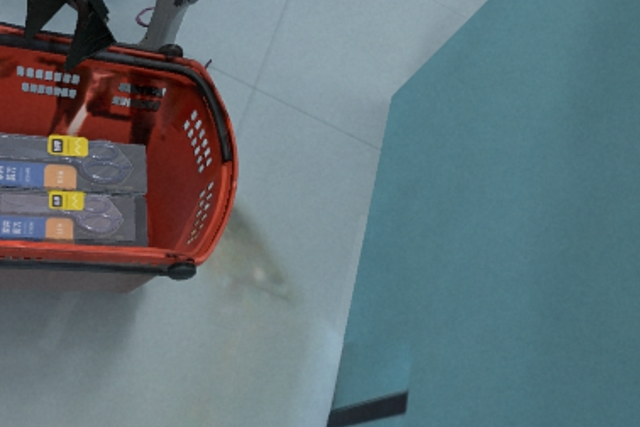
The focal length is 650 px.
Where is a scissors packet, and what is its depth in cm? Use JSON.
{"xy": [75, 166], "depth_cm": 112.3}
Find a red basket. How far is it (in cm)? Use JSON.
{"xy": [173, 168], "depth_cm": 121.3}
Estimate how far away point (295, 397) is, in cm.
131.8
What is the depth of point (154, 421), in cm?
120.0
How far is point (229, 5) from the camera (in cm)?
170.9
